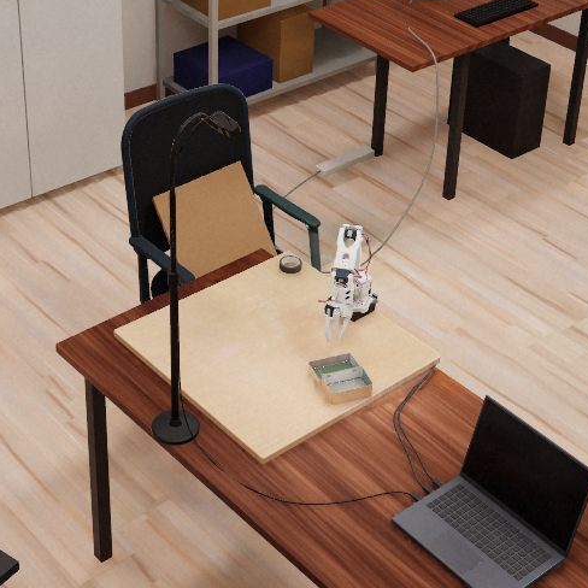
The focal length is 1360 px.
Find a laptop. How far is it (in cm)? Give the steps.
Pixel: (530, 519)
Edge pixels: (451, 574), (553, 442)
Apparent size = sqrt((553 - 451)^2 + (574 - 442)^2) = 167 px
Actual size: about 35.4 cm
Distance from the camera = focal length * actual size / apparent size = 1360 * 35.4 / 167 = 288.3 cm
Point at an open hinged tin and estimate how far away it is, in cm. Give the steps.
Pixel: (336, 377)
Edge pixels: (318, 384), (366, 373)
Apparent size = sqrt((366 - 318)^2 + (384 - 373)^2) = 49 px
Actual size: about 12.3 cm
Distance from the camera = focal length * actual size / apparent size = 1360 * 12.3 / 49 = 341.4 cm
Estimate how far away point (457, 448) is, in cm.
320.9
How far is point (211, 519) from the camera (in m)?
3.994
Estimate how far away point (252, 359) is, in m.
3.440
